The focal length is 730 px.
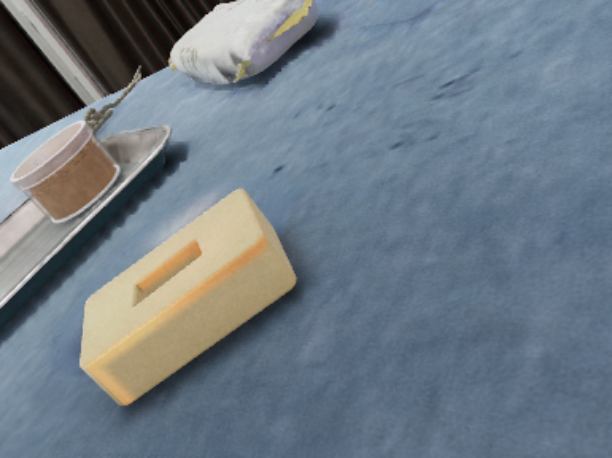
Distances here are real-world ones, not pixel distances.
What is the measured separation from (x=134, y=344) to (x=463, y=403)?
0.515ft

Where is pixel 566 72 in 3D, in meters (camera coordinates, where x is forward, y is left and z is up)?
(0.343, -0.120, 0.072)

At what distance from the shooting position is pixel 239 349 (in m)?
0.319

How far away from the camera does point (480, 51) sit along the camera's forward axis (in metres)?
0.413

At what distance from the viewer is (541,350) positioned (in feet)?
0.741

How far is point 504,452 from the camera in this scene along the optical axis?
0.205 metres

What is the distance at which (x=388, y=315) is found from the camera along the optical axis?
10.99 inches

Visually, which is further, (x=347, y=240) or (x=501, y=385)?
(x=347, y=240)

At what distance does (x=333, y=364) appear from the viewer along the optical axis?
275 millimetres

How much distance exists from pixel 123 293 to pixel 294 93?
241 millimetres

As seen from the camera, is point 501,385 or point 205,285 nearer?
point 501,385

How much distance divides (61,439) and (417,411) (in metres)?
0.193

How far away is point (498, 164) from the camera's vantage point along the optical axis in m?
0.316

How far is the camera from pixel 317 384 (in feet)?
0.891

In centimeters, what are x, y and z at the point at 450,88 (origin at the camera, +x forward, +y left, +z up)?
(39.9, -7.8, 7.6)

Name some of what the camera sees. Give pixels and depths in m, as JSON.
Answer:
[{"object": "round container", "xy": [78, 161], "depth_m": 0.595}, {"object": "pale yellow block", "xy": [224, 282], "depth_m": 0.321}]

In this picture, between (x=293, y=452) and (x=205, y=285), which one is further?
(x=205, y=285)

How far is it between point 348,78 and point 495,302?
0.916 ft
